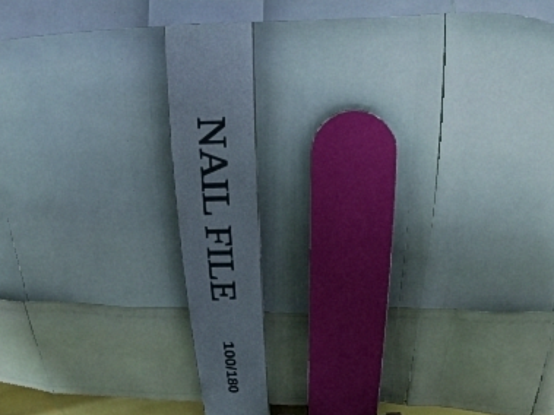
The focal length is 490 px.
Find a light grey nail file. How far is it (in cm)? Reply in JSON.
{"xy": [200, 89], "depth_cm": 10.3}
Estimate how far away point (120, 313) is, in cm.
12.7
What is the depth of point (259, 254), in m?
0.12
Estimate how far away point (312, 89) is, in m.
0.11
